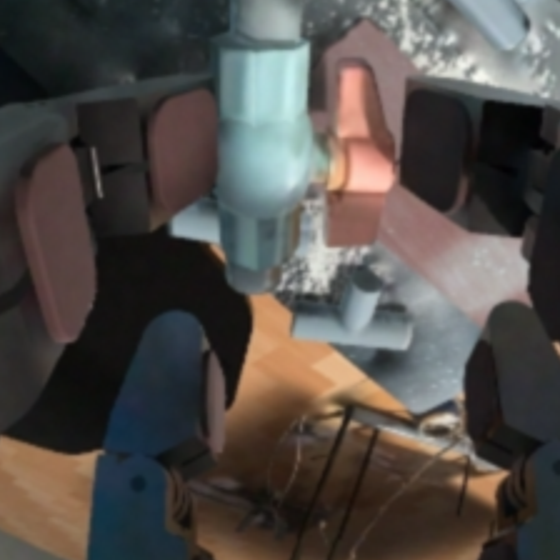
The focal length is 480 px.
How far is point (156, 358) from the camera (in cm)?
14.7
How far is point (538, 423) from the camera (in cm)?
12.2
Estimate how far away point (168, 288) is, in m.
0.379
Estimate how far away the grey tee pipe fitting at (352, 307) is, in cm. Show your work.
Actual size ≈ 8.3 cm
Edges: (295, 301), (409, 313)
Apparent size = √((409 - 295)² + (313 - 301)²) = 115 px
Distance = focal length · actual size / apparent size = 480 · 8.3 / 115 = 34.6 cm
